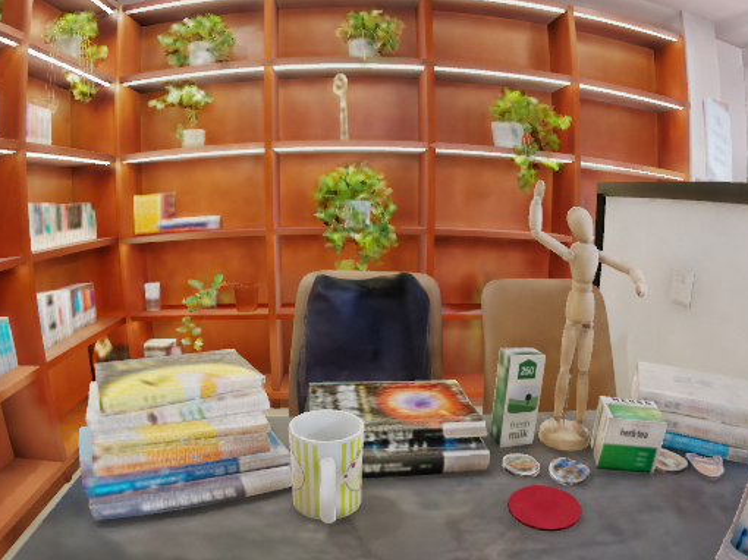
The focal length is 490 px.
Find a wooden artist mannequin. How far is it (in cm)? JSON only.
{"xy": [588, 261], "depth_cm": 55.5}
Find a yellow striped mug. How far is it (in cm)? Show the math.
Location: (319, 458)
Opposite edges: (292, 466), (362, 466)
Span in the image = 362 - 292 = 70 px
Actual span ~ 7.2 cm
Depth = focal length * actual span / span in the image = 490 * 7.2 / 70 = 50.4 cm
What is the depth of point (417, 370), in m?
1.136
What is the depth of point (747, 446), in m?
0.509
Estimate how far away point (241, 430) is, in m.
0.558
